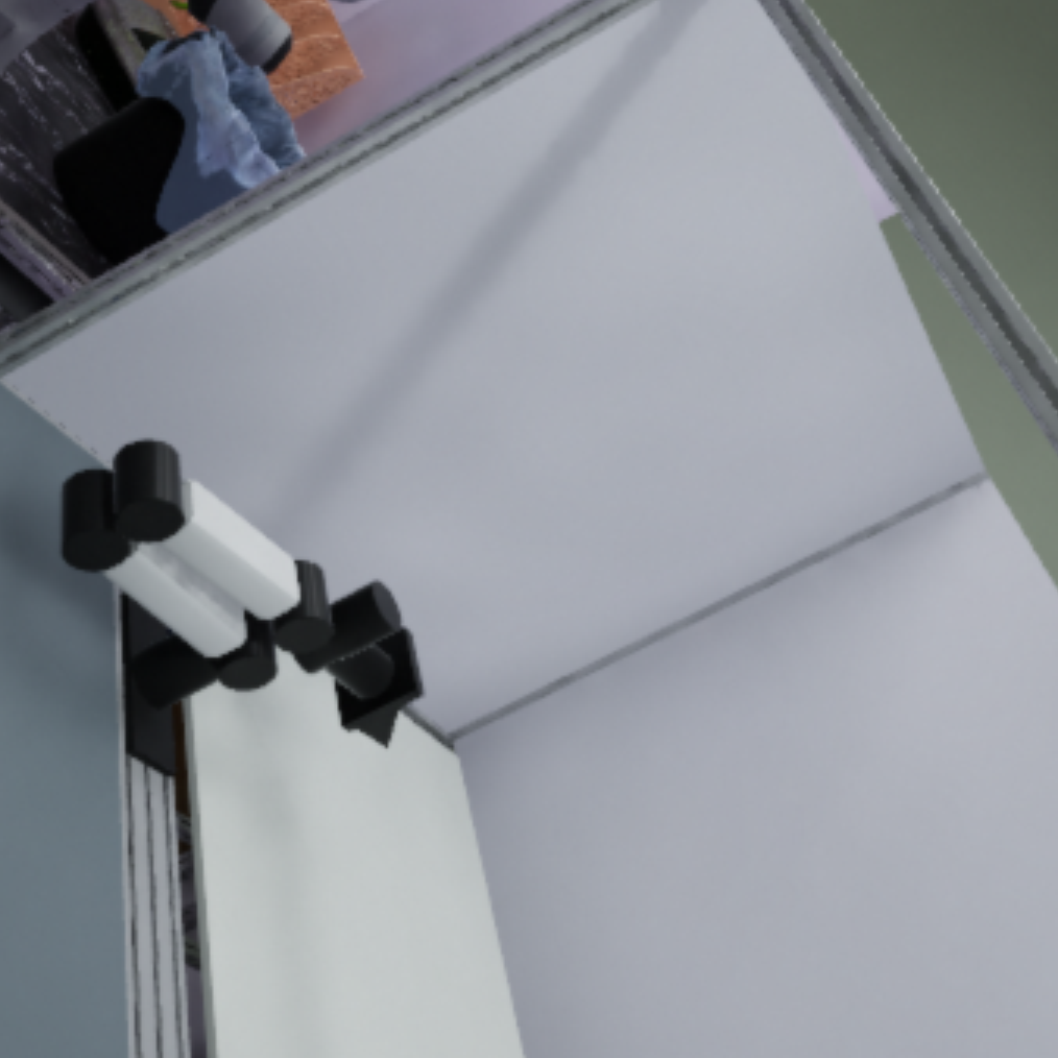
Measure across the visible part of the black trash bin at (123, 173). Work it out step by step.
Physical size ~ 17.5 cm
Opposite edges: (72, 218), (178, 151)
Size in pixels = sqrt((178 - 72)**2 + (218 - 151)**2) = 125 px
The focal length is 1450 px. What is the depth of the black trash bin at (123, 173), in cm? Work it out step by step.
Depth = focal length * physical size / size in pixels = 1450 * 17.5 / 125 = 203.0 cm
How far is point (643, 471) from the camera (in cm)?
195.5
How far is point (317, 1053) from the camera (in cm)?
149.2
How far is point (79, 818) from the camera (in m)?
1.329
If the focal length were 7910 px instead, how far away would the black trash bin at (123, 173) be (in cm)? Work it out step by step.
Depth = focal length * physical size / size in pixels = 7910 * 17.5 / 125 = 1107.4 cm
